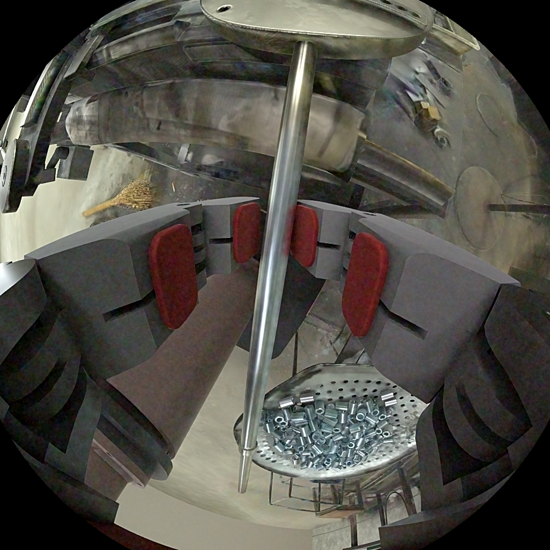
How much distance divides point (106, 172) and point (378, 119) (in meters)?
1.49

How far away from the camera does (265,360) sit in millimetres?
133

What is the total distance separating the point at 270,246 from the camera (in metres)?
0.11

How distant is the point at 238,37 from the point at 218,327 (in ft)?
1.16

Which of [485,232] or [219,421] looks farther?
[219,421]

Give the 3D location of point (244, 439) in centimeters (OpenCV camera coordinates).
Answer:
(-3.0, 16.0, 16.4)

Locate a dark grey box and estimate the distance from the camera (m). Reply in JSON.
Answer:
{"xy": [69, 166], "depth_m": 0.307}

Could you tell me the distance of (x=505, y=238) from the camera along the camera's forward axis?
29.29 inches

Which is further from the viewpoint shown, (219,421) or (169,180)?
(219,421)

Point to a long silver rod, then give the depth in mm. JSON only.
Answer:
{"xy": [268, 295], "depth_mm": 120}

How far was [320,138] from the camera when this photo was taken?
0.622 feet

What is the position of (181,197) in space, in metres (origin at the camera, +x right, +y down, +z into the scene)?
(-0.459, -0.380, 0.939)

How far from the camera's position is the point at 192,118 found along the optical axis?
0.20 metres

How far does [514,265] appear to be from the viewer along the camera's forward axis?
0.76 m

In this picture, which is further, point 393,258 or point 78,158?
point 78,158

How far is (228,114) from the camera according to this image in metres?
0.19

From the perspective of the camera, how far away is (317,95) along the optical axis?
6.24 inches

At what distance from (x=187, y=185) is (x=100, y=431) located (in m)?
1.04

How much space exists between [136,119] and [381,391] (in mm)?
563
